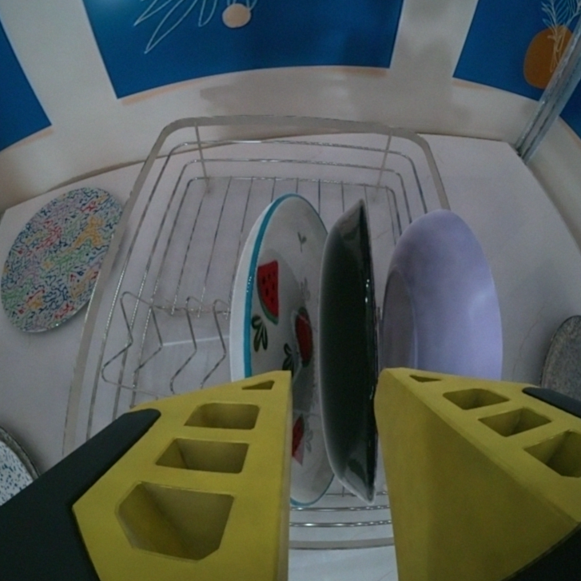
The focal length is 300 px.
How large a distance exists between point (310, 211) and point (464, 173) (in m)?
0.398

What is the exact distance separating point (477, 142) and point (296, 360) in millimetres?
604

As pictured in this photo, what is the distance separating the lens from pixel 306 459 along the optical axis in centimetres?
18.4

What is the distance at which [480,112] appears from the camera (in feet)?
1.454

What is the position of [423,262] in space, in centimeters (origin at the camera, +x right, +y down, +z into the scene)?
(7.0, -1.5, 14.7)

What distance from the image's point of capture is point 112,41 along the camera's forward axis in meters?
0.251

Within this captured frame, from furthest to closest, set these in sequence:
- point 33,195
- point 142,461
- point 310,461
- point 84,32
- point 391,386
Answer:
1. point 33,195
2. point 84,32
3. point 310,461
4. point 391,386
5. point 142,461

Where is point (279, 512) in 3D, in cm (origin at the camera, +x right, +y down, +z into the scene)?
(-0.1, 2.0, 2.2)

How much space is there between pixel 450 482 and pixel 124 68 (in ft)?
1.623

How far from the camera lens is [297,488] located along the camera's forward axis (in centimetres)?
15.2

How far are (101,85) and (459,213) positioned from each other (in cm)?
57.0

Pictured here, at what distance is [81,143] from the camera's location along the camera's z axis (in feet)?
1.237

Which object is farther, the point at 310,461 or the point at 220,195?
the point at 220,195

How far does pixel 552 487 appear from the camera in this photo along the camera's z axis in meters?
0.017

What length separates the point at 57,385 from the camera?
0.936ft

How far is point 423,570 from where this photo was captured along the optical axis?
34 millimetres

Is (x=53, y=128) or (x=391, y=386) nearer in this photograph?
(x=391, y=386)
